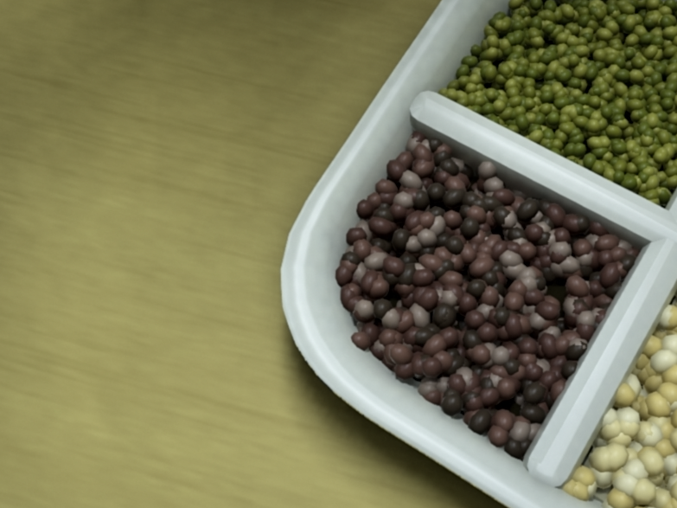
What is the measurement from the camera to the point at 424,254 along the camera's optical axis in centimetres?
26.9

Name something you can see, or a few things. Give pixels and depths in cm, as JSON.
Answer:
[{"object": "white divided plate", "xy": [443, 35], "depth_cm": 28.5}]

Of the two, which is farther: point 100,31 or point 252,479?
point 100,31

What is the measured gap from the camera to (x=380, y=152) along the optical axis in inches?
10.80

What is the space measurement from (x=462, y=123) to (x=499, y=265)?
3.9 cm

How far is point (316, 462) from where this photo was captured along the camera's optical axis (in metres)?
0.267

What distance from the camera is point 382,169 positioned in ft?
0.905

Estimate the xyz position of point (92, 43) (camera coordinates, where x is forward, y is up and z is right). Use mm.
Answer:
(320, 63, -74)

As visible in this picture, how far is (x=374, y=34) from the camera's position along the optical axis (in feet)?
1.031

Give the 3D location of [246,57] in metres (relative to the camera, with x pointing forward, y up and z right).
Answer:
(0.314, 0.058, -0.027)

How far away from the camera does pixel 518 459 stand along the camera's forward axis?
246 mm

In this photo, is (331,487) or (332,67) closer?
(331,487)

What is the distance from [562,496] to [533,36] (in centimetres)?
12.4

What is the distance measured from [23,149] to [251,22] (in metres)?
0.076

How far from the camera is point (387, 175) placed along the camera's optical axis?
27.7cm

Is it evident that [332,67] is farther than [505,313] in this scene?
Yes

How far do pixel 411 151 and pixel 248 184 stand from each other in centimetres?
4.9

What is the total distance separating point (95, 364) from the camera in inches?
11.09
